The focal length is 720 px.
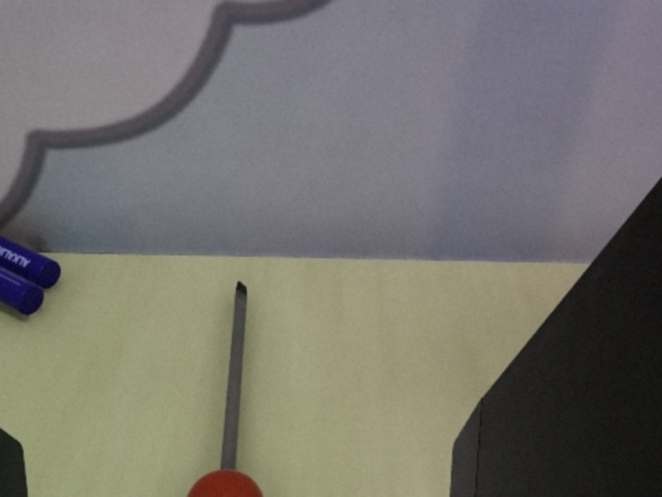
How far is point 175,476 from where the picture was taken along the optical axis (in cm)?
24.9

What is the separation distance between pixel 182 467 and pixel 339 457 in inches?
2.18

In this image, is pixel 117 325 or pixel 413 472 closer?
pixel 413 472

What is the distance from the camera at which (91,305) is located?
0.317 m

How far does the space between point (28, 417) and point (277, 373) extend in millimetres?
95

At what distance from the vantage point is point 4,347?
29.5 cm

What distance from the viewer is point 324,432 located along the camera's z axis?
267 millimetres

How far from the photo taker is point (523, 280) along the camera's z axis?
0.344 m

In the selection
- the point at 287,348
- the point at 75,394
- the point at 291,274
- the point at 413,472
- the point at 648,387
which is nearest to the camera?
the point at 648,387

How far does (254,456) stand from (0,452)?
0.175 meters

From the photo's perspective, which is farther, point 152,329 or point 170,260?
point 170,260

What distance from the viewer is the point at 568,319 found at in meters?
0.057

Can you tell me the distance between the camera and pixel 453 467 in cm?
9.8

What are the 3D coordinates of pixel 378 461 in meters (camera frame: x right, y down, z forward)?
(0.017, 0.076, 0.258)

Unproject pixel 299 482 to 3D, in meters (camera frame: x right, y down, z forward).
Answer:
(-0.011, 0.081, 0.250)

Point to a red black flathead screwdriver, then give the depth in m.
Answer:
(208, 486), 0.217 m

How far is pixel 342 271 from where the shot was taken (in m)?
0.344

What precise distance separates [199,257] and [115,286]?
0.138 feet
